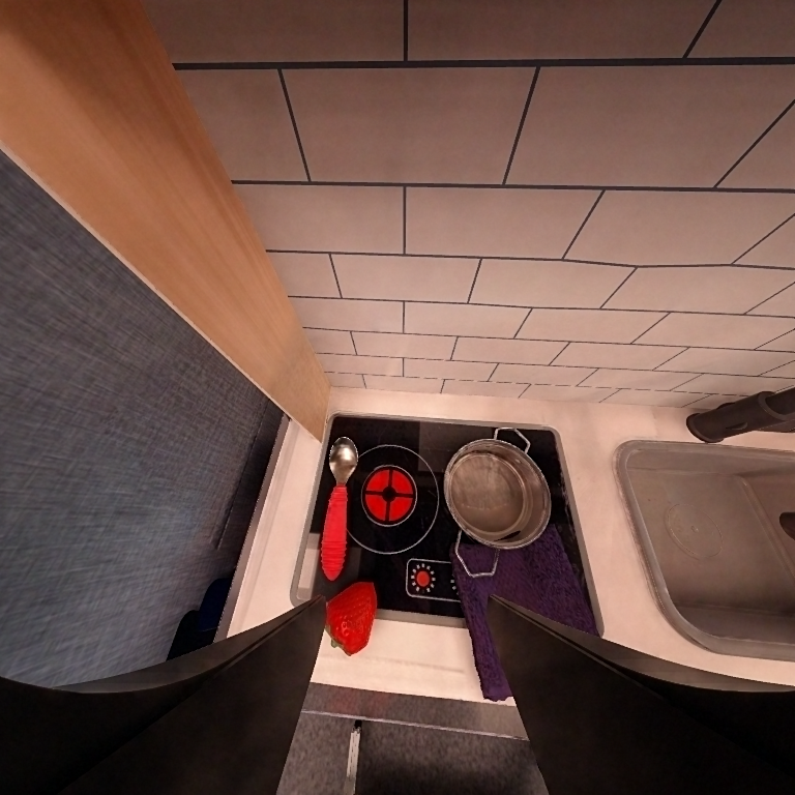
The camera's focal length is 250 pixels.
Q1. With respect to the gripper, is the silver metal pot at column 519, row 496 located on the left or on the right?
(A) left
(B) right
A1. B

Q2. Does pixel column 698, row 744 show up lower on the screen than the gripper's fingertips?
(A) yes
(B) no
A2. A

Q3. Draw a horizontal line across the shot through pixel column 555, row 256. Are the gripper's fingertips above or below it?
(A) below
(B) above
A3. A

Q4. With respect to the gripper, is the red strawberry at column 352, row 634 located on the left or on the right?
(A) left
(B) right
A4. A

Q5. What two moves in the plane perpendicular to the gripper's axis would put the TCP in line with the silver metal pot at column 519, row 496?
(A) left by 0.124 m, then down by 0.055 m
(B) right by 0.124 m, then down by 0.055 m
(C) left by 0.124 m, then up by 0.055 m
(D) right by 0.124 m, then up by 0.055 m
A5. B

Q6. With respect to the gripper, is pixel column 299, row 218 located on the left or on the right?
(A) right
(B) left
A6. B

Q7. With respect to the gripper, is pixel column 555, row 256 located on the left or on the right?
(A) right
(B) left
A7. A

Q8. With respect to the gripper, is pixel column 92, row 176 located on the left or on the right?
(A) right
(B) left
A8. B

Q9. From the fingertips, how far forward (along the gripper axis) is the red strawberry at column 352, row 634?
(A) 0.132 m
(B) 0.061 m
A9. B

